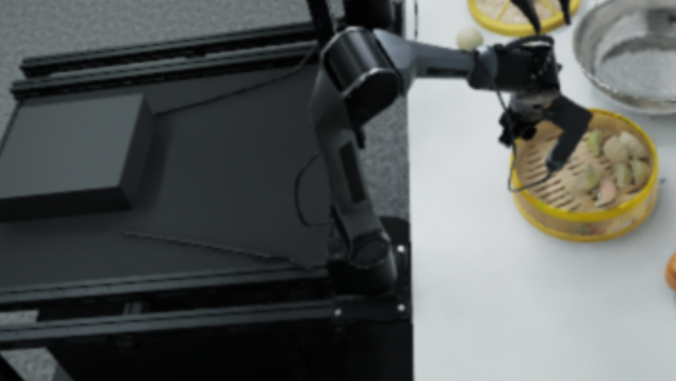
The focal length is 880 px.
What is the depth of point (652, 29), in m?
1.590
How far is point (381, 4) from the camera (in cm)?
165.7
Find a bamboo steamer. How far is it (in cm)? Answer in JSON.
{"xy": [572, 223], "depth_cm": 128.5}
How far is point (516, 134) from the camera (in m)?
1.275
